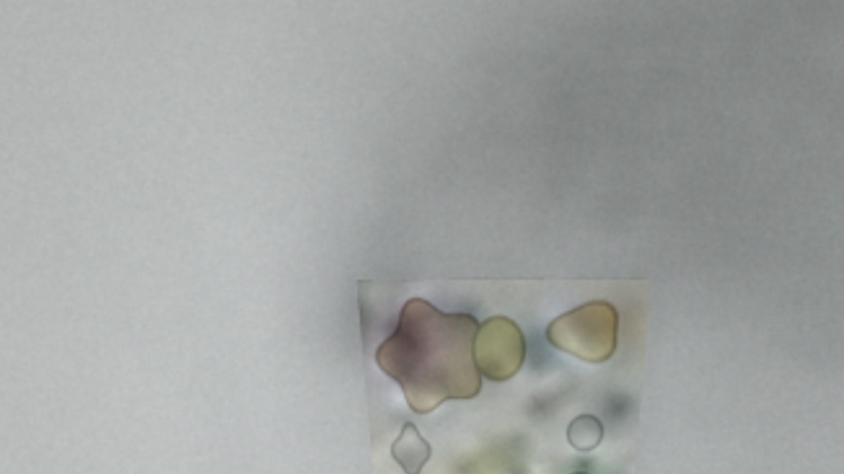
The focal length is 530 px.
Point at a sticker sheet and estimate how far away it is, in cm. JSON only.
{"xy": [524, 410], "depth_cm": 13.3}
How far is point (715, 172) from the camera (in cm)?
11.7
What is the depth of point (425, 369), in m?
0.131
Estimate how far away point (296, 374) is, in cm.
13.5
